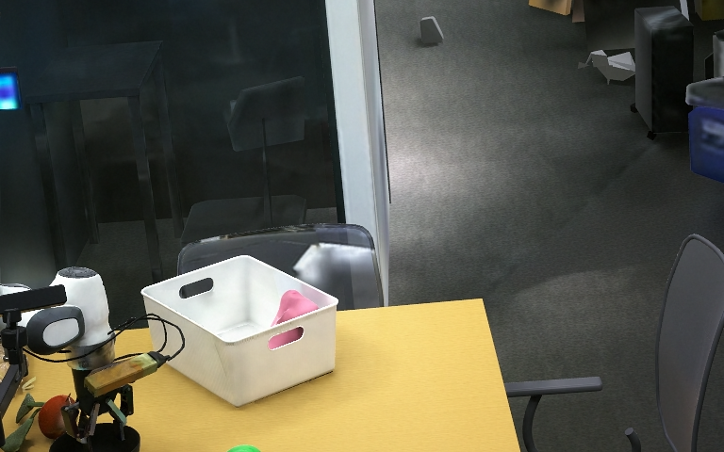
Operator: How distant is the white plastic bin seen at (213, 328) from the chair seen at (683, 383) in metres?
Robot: 1.03
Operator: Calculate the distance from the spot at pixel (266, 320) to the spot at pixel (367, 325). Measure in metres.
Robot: 0.22
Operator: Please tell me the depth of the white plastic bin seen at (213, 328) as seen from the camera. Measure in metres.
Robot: 3.56
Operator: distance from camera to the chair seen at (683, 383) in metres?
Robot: 3.36
